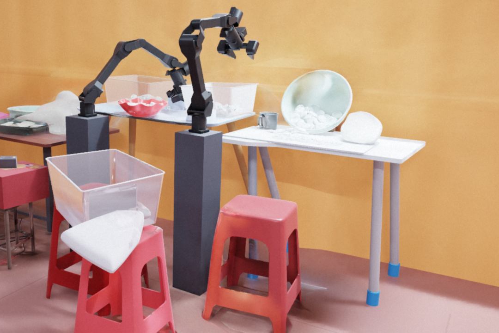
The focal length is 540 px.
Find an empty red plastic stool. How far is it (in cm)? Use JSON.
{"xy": [245, 219], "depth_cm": 196.7}
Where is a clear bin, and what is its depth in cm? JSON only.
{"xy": [88, 193], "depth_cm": 165.7}
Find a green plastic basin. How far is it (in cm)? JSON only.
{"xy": [315, 90], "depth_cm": 260.3}
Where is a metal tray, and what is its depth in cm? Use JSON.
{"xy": [20, 128], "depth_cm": 291.3}
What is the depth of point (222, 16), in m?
2.173
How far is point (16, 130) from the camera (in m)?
2.928
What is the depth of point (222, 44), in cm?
238.2
